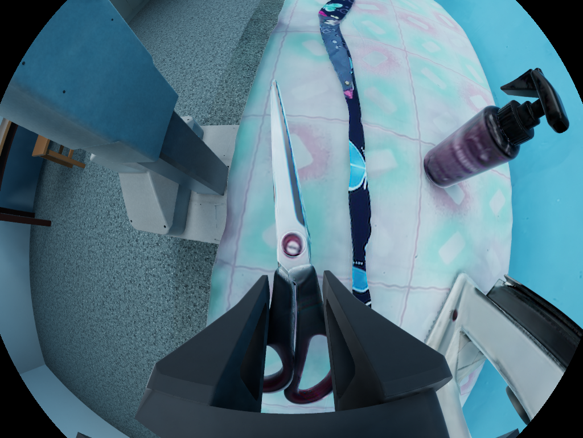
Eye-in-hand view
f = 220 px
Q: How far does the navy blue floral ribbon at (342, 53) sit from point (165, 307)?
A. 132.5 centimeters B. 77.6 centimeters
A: A
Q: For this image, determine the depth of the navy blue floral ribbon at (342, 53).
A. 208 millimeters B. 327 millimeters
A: A
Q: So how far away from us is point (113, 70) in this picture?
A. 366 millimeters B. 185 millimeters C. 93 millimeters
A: B
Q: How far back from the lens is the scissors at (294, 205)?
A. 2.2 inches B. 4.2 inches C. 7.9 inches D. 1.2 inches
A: B
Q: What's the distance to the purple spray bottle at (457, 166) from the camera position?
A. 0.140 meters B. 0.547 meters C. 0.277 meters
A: A
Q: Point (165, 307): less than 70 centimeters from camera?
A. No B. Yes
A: A
